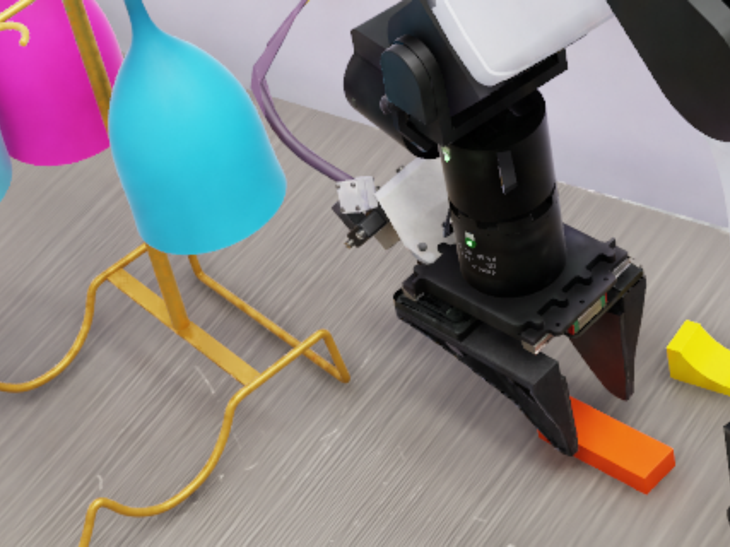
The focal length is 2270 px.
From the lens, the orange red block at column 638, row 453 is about 4.0ft away.
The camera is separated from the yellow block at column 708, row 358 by 4.2ft.
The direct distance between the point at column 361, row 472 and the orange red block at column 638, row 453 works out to 0.5ft.
